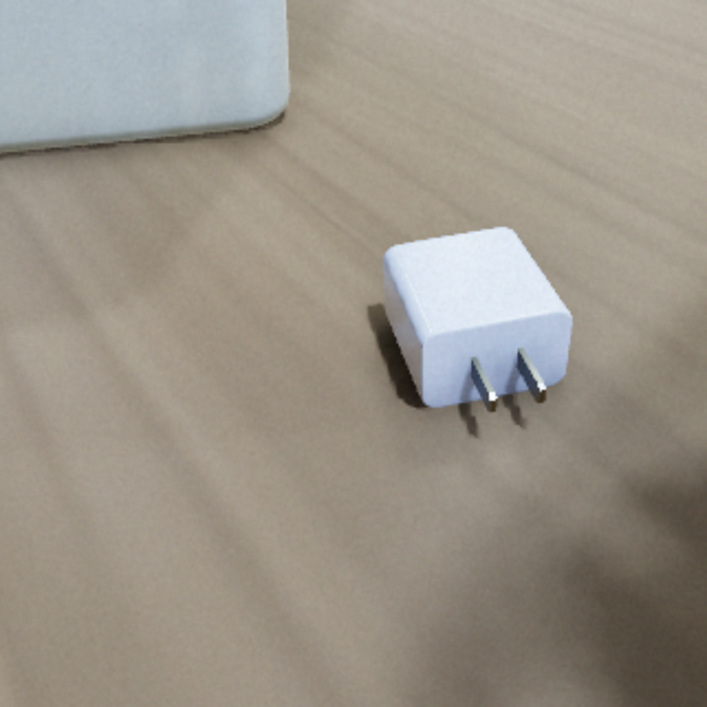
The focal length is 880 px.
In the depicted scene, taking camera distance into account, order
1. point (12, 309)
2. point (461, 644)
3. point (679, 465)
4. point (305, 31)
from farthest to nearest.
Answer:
point (305, 31) > point (12, 309) > point (679, 465) > point (461, 644)

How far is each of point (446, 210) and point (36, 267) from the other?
5.77 inches

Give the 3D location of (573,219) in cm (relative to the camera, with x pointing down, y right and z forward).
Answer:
(-4.7, 7.7, 30.6)

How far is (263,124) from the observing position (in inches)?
14.88

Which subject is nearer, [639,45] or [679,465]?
[679,465]

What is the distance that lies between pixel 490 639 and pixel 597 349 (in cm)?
10.0

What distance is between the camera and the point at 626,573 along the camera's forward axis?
19.6 cm

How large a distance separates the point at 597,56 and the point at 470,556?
0.294 metres

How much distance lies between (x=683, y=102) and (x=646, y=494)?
22.1 centimetres

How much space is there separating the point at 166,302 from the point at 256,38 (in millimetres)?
128

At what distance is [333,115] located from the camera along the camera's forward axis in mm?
380

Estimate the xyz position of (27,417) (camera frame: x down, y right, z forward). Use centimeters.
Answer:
(1.8, -9.2, 24.5)

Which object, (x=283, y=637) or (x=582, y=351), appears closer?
(x=283, y=637)

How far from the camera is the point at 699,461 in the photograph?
0.220 meters

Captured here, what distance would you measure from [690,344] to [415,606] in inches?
4.62

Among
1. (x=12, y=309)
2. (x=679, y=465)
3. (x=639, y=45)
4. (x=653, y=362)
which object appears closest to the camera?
(x=679, y=465)

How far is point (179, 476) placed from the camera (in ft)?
0.737

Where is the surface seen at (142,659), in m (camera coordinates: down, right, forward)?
(0.065, -0.045, 0.186)

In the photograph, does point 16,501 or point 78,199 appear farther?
point 78,199

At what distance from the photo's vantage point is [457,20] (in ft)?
1.502

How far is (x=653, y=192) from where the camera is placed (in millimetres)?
317

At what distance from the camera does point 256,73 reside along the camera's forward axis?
35.4 centimetres

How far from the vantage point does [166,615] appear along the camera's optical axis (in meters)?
0.194
